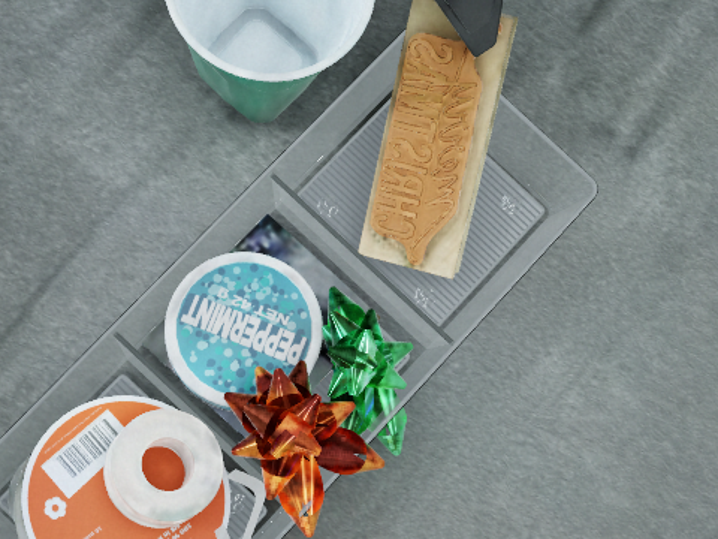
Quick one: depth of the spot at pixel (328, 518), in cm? 78.7
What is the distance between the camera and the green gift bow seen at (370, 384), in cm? 76.5
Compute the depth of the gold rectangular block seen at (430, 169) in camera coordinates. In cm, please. 77.1
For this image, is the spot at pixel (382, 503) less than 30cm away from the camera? no
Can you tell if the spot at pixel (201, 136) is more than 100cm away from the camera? no
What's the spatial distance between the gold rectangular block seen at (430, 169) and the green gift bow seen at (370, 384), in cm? 11.1
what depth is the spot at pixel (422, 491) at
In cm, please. 79.4
